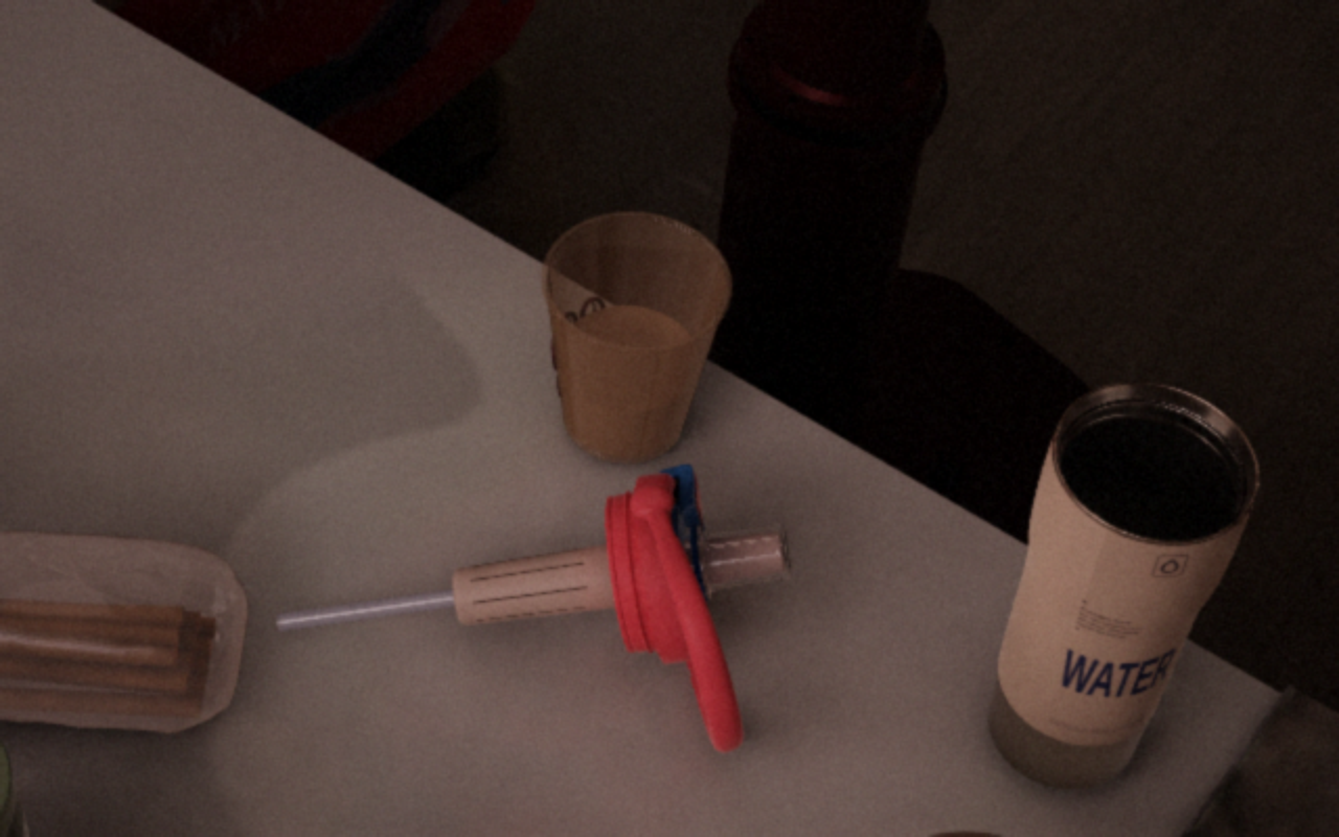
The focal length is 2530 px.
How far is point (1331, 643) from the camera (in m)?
2.270
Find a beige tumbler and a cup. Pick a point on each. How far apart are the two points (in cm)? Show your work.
Beige tumbler: pixel (1072, 628), depth ≈ 107.7 cm
Cup: pixel (628, 392), depth ≈ 122.1 cm
Difference in the image plane ≈ 21.6 cm
Depth difference = 122.1 - 107.7 = 14.4 cm
Distance = sqrt(difference in the image plane^2 + depth difference^2) = sqrt(21.6^2 + 14.4^2) = 26.0 cm
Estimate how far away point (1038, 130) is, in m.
2.673
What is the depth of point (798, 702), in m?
1.193
